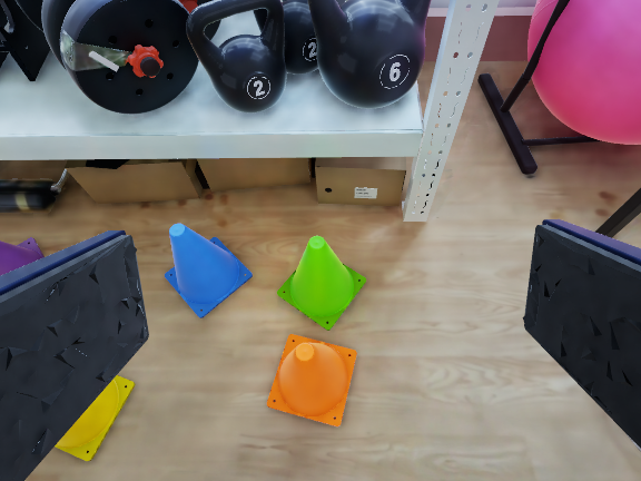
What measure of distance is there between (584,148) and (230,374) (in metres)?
0.94

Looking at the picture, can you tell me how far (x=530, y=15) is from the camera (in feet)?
3.22

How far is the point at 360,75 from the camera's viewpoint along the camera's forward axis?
57.5 centimetres

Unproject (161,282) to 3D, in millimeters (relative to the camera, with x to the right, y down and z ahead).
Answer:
(-315, 83, 795)

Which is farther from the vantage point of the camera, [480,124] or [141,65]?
[480,124]

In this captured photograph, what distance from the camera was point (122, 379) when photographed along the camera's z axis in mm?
697

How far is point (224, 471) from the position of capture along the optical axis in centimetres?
62.2

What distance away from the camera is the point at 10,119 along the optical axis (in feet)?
2.23

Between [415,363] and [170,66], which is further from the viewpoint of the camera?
[415,363]

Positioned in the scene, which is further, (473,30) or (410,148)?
(410,148)

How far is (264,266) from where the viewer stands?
801 millimetres

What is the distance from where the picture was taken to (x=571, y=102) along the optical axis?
0.77 meters

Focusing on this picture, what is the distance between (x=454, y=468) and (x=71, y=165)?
0.89 meters

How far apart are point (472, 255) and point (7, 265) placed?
892mm

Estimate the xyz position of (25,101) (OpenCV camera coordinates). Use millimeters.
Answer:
(-511, -240, 702)

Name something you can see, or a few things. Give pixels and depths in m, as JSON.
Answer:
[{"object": "green cone", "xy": [329, 295], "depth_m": 0.699}, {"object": "small black kettlebell", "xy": [255, 58], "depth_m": 0.595}, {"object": "blue cone", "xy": [213, 281], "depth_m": 0.731}]

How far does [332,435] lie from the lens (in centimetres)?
63.8

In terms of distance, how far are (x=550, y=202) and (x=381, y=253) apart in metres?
0.40
